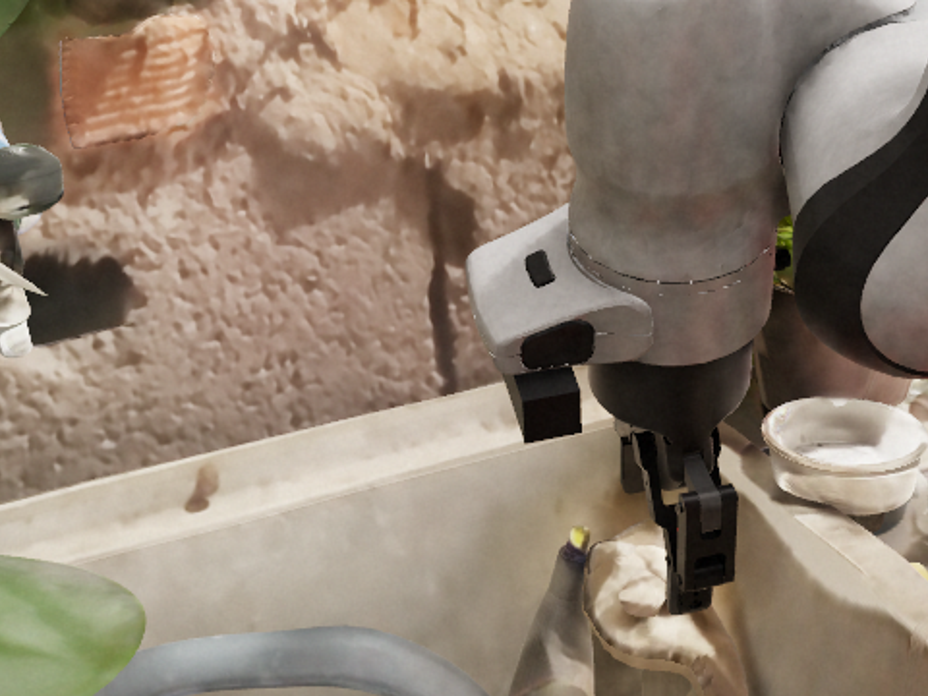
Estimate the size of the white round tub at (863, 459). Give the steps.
Real span ~ 7.8 cm
Edges: (762, 426), (916, 475)
Span in pixels = sqrt((916 - 762)**2 + (475 - 426)**2) = 162 px
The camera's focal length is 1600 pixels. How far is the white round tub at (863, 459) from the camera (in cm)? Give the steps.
Depth = focal length * real span / span in pixels = 1600 * 7.8 / 162 = 77.0 cm
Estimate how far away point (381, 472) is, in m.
0.836
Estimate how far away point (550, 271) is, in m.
0.670
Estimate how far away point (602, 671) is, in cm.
95.0
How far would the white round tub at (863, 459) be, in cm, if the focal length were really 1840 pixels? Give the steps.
Depth = focal length * real span / span in pixels = 1840 * 7.8 / 162 = 88.6 cm
